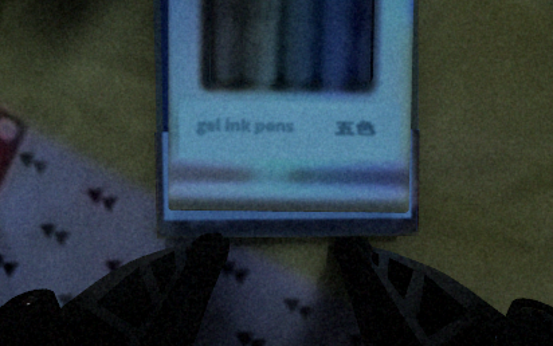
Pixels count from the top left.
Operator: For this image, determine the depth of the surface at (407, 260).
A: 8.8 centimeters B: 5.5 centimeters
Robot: A
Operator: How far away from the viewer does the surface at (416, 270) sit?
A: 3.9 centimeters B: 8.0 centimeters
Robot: B
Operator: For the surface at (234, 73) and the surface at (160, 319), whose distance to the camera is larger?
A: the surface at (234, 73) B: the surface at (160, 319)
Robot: A
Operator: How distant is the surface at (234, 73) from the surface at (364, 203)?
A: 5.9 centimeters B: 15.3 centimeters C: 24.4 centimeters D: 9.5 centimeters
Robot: A
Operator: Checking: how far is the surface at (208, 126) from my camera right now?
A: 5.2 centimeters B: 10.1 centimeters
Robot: B
